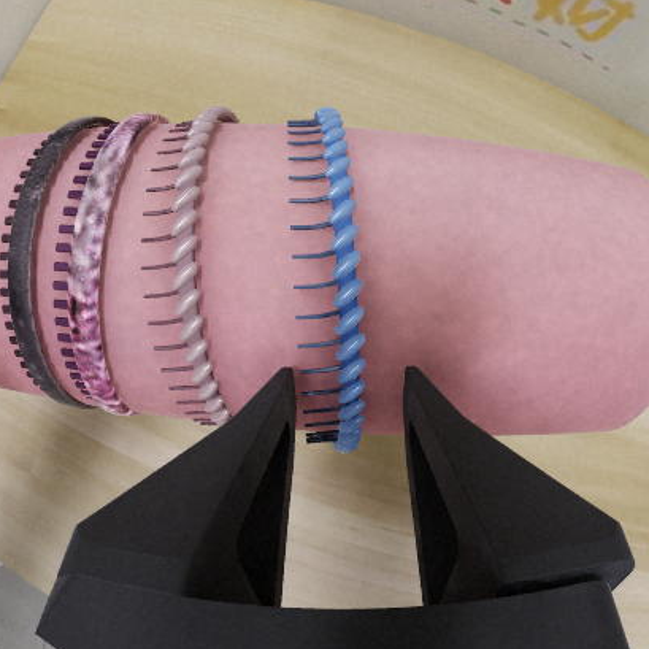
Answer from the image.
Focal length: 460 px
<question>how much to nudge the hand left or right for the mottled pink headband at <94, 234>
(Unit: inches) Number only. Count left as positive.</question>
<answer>2.7</answer>
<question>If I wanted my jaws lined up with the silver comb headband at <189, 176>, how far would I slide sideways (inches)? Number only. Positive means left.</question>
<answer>1.7</answer>
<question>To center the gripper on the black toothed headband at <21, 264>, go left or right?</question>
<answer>left</answer>
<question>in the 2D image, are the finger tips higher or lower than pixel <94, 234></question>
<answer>lower</answer>
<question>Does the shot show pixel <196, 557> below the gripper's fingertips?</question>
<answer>yes</answer>
